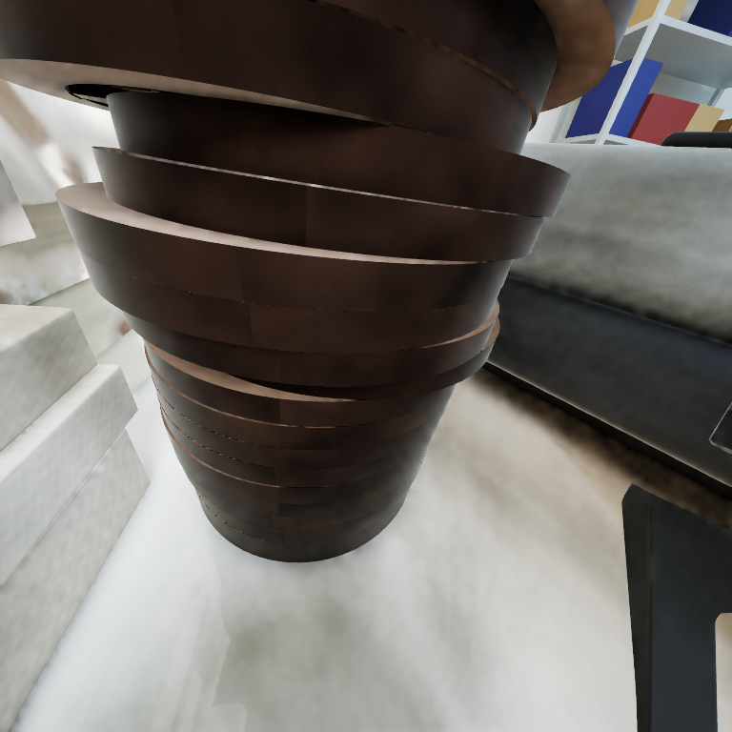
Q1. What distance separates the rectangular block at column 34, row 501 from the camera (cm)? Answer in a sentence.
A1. It's about 9 centimeters away.

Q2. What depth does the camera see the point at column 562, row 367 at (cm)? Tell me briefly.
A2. Around 19 centimeters.

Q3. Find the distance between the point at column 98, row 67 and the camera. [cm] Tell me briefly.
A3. Roughly 4 centimeters.

